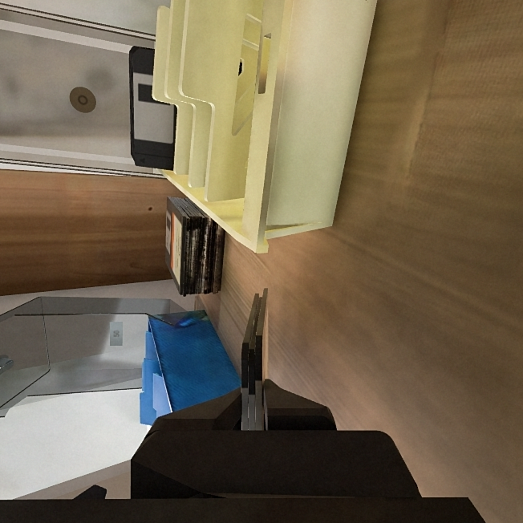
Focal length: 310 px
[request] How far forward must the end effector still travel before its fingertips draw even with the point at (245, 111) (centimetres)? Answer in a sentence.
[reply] The remaining forward travel before the fingers are even with the point at (245, 111) is 3.9cm.
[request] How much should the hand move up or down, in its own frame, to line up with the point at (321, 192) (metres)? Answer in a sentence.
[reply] The gripper's vertical error to the point at (321, 192), expressed in its own frame, is 0.106m up.
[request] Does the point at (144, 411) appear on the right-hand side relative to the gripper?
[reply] No
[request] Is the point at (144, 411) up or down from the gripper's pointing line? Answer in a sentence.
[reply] For pointing at the point at (144, 411), the required vertical shift in the end effector's frame is down.
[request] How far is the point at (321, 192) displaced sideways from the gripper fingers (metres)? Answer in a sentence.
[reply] To be in line with the point at (321, 192), the fingertips should slide 0.034m right.
